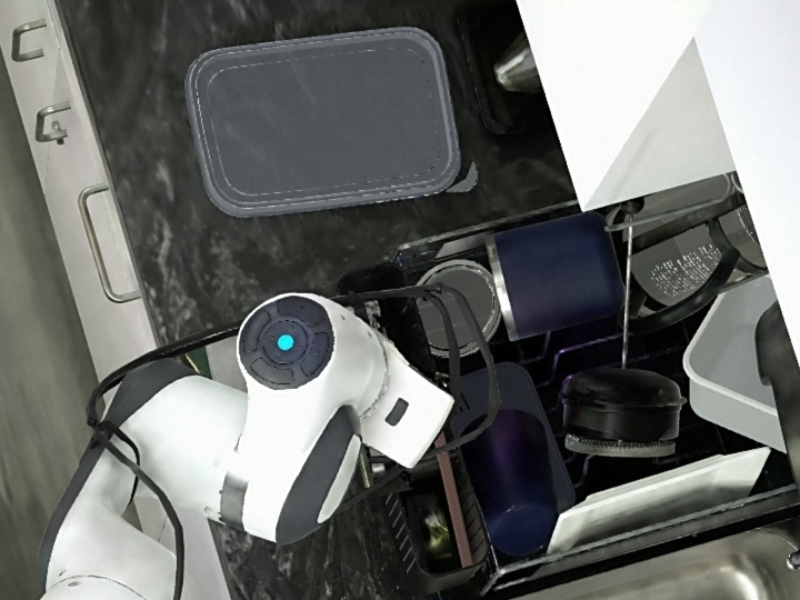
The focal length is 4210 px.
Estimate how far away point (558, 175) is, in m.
3.665
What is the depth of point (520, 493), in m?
3.419
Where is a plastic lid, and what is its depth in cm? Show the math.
Pixel: (278, 147)
Edge pixels: (193, 138), (453, 106)
Apparent span = √((453 - 193)² + (138 - 106)²) = 262 px
True span ≈ 22.7 cm
Depth = focal length × true span / apparent span = 4210 × 22.7 / 262 = 364.8 cm
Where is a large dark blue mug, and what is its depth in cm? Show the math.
Pixel: (553, 263)
Edge pixels: (496, 288), (616, 259)
Apparent span = √((616 - 496)² + (288 - 259)²) = 123 px
True span ≈ 10.1 cm
Depth = focal length × true span / apparent span = 4210 × 10.1 / 123 = 345.7 cm
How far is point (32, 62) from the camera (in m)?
4.116
